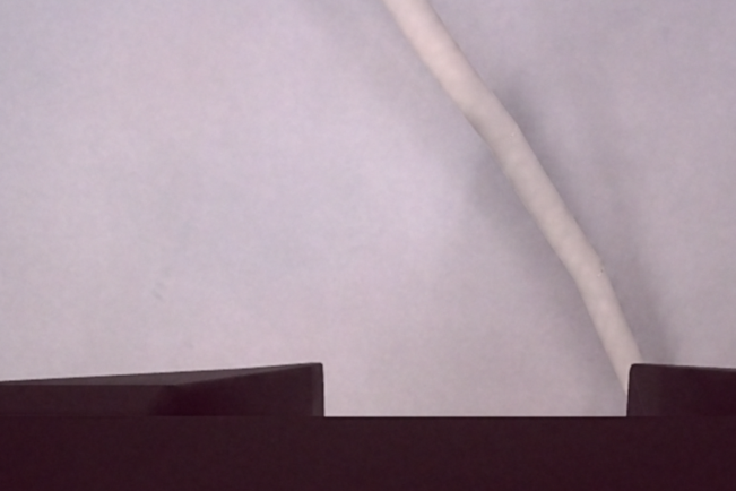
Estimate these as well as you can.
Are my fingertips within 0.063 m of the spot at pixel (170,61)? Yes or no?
no
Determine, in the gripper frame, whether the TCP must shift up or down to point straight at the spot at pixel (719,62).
It's up in the gripper's frame.
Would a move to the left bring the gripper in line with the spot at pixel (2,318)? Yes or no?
yes
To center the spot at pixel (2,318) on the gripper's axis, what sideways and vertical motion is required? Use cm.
Go 11.7 cm to the left and 1.2 cm down.
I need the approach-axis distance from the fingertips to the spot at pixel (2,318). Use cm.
Approx. 7.6 cm.
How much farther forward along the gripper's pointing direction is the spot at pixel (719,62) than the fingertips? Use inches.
Still 2.3 in.
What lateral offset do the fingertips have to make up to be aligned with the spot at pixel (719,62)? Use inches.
That's 2.3 in to the right.
